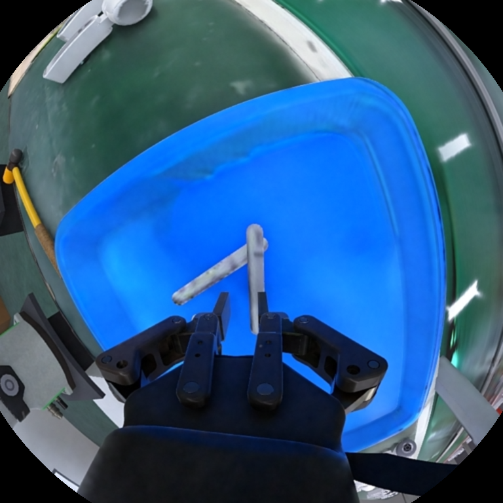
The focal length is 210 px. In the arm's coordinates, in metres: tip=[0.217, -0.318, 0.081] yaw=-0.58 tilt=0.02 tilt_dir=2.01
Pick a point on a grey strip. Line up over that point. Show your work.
Grey strip: at (257, 259)
Going straight down, the gripper lands at: (245, 296)
Offset right in the picture ≈ 0.011 m
Offset up in the picture ≈ 0.034 m
Picture right, in the arm's axes = (cos(yaw), sin(yaw)) = (cos(-0.58), sin(-0.58)) = (0.836, -0.548)
Picture up, in the arm's axes = (-sin(yaw), cos(yaw)) = (0.548, 0.836)
Move = offset right × picture right + offset up × picture up = 0.011 × (0.836, -0.548) + 0.034 × (0.548, 0.836) = (0.028, 0.022) m
Goal = tip + move = (0.217, -0.318) + (0.028, 0.022) = (0.245, -0.296) m
Distance to move = √(0.028² + 0.022²) = 0.036 m
Lined up before moving (within 0.02 m)? 0.036 ≥ 0.02, so no
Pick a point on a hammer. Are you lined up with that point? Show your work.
Hammer: at (35, 221)
Going straight down, the gripper lands at: (245, 296)
Offset right in the picture ≈ -0.263 m
Offset up in the picture ≈ 0.088 m
Picture right, in the arm's axes = (cos(yaw), sin(yaw)) = (cos(-0.58), sin(-0.58)) = (0.836, -0.548)
Picture up, in the arm's axes = (-sin(yaw), cos(yaw)) = (0.548, 0.836)
Move = offset right × picture right + offset up × picture up = -0.263 × (0.836, -0.548) + 0.088 × (0.548, 0.836) = (-0.172, 0.218) m
Goal = tip + move = (0.217, -0.318) + (-0.172, 0.218) = (0.045, -0.100) m
Distance to move = √((-0.172)² + 0.218²) = 0.278 m
Lined up (within 0.02 m)? 0.278 ≥ 0.02, so no
